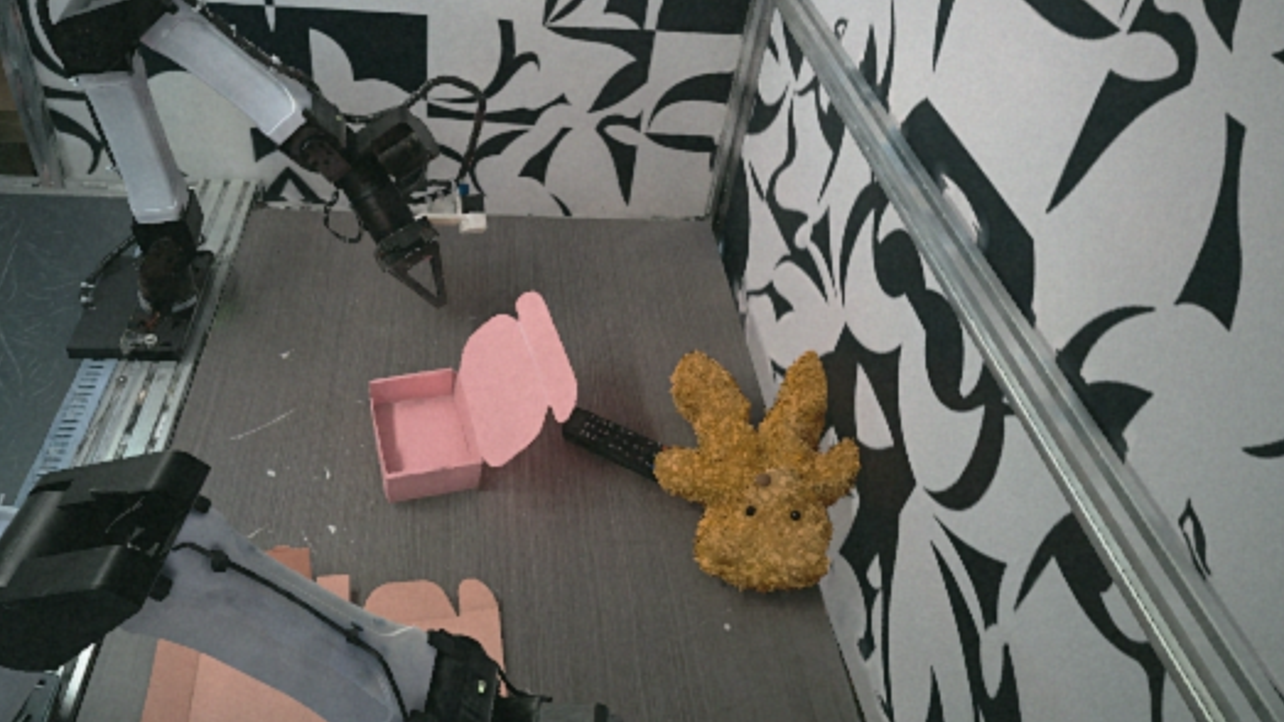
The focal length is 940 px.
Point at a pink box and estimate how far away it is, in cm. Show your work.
Location: (411, 450)
Endpoints: (378, 459), (565, 353)
Size in the image = sqrt((565 - 378)^2 + (459 - 353)^2) = 215 px
Physical size: about 25.0 cm
Distance from the camera = focal length * physical size / size in the image = 940 * 25.0 / 215 = 109.3 cm
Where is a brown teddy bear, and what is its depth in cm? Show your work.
Location: (786, 539)
Endpoints: (653, 471), (859, 471)
Size in the image = 859 - 653 = 206 px
Physical size: about 22.2 cm
Distance from the camera = focal length * physical size / size in the image = 940 * 22.2 / 206 = 101.3 cm
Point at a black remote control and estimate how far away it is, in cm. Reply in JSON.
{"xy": [610, 448], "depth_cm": 108.5}
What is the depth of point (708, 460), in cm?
104.3
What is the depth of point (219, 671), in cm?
86.0
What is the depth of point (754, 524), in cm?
94.5
